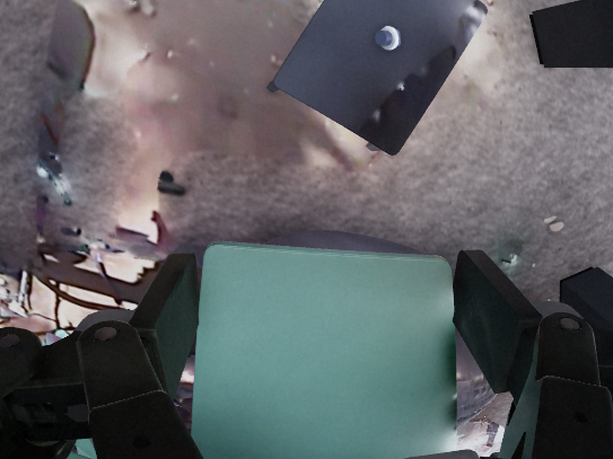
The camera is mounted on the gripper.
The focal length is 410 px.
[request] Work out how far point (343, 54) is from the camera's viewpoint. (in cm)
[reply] 48.0
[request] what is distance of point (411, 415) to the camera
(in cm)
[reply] 12.7
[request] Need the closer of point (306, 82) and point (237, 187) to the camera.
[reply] point (306, 82)
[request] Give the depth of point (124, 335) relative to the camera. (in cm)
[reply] 6.4
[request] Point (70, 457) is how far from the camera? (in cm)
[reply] 44.4
